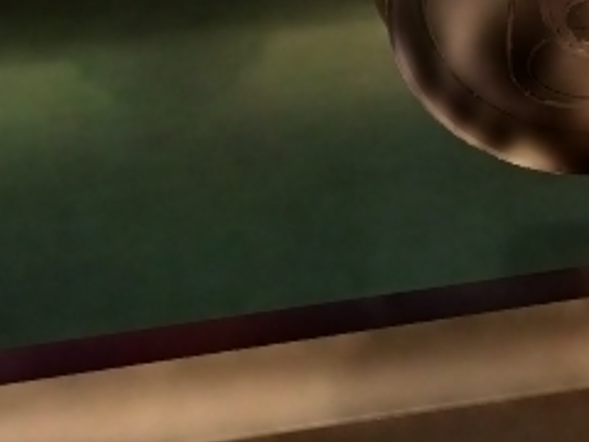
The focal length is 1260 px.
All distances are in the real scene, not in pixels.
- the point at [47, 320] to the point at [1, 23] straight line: 0.141 m
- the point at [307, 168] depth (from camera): 0.371 m
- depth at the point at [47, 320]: 0.346 m
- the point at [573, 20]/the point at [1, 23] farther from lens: the point at [1, 23]
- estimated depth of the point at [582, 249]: 0.332 m
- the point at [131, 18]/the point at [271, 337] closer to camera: the point at [271, 337]
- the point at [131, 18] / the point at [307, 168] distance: 0.103 m
